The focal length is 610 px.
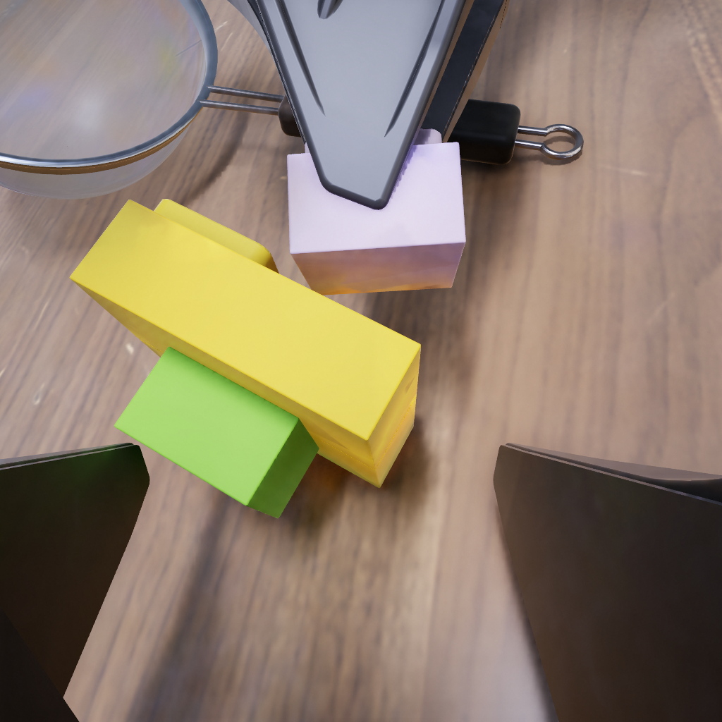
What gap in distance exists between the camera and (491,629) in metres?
0.135

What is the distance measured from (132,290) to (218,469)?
0.037 metres

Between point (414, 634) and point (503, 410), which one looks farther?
point (503, 410)

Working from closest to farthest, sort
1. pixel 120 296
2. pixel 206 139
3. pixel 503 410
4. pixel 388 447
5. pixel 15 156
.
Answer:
pixel 120 296 → pixel 388 447 → pixel 503 410 → pixel 15 156 → pixel 206 139

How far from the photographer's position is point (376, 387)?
0.337 ft

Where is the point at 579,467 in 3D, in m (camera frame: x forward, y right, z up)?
(0.084, 0.030, -0.015)

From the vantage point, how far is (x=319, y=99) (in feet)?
0.361

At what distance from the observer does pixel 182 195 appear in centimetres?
26.3

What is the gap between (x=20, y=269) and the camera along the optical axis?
0.857 ft

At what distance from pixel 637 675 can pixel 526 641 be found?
0.218 ft

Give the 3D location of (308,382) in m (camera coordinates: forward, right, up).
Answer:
(0.104, -0.009, -0.004)

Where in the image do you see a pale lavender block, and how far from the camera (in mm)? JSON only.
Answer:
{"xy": [338, 243], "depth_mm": 110}

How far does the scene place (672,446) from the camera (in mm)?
148

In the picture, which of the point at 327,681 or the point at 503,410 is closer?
the point at 327,681

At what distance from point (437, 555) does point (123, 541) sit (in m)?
0.071

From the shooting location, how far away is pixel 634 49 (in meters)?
0.243

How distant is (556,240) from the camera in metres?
0.195

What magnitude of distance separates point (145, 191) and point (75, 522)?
0.675 ft

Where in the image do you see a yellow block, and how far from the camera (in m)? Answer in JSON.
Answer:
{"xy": [168, 270], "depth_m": 0.112}
